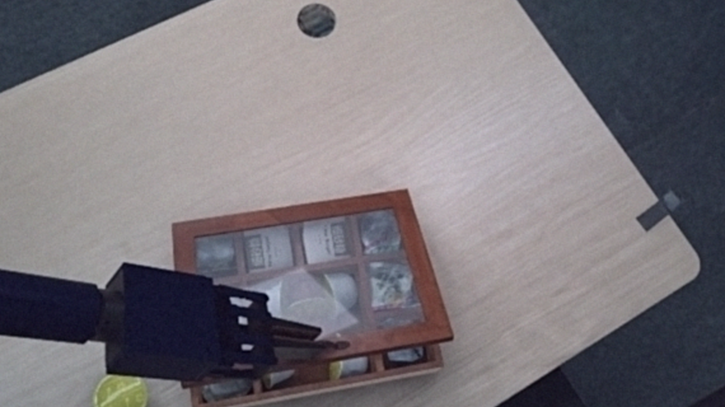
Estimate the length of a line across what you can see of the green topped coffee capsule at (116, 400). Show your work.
Real size ≈ 5.4 cm
Edge pixels: (92, 400), (147, 400)
Size in the image = 147 − 92 = 55 px
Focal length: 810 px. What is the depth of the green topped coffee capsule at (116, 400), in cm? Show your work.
Depth = focal length × real size ÷ size in the image = 810 × 5.4 ÷ 55 = 79.5 cm
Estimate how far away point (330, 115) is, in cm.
99.0
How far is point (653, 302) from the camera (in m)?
0.95
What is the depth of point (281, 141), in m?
0.97
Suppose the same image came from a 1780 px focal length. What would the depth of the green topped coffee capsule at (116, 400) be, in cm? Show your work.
Depth = focal length × real size ÷ size in the image = 1780 × 5.4 ÷ 55 = 174.8 cm
